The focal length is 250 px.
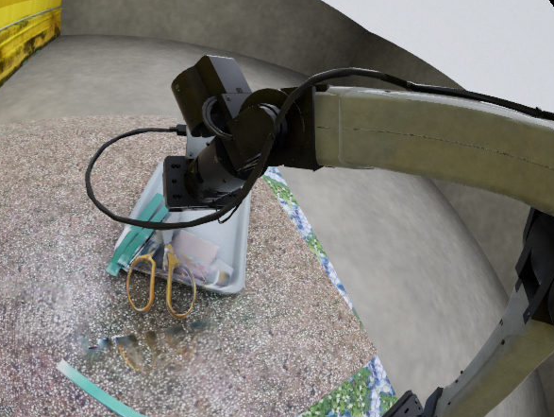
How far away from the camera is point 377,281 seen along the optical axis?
1.447m

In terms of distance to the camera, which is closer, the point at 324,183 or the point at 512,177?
the point at 512,177

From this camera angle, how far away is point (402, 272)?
5.344 ft

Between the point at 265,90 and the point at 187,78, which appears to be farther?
the point at 187,78

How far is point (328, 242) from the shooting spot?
1485 mm

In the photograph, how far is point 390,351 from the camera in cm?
111.2

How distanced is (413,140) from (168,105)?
82.39 inches

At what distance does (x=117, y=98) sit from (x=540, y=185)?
7.383 ft

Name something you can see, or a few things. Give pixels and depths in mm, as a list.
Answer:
- gold handled scissors (169,251): 340 mm

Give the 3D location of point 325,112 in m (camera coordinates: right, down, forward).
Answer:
(0.030, -0.059, 0.146)

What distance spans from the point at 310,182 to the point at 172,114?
1179 mm

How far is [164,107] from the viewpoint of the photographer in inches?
69.35

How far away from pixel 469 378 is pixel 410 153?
22.8 cm

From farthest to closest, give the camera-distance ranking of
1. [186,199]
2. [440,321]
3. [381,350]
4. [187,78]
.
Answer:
[440,321] > [381,350] > [186,199] > [187,78]

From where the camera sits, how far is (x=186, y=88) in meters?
0.207

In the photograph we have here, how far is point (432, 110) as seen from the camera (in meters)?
0.117

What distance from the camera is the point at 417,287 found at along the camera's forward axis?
1596mm

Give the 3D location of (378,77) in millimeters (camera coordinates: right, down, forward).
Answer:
(66, -85, 138)
